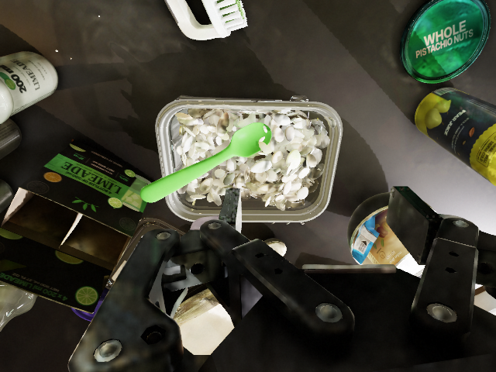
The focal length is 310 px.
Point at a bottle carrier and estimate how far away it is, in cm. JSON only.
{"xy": [101, 207], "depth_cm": 31.6}
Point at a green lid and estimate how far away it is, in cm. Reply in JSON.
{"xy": [462, 35], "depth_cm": 32.2}
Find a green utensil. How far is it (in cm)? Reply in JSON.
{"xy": [246, 139], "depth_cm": 33.6}
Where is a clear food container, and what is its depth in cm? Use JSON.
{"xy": [170, 163], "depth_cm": 32.8}
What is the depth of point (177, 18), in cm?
29.4
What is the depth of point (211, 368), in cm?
6.8
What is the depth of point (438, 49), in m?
0.329
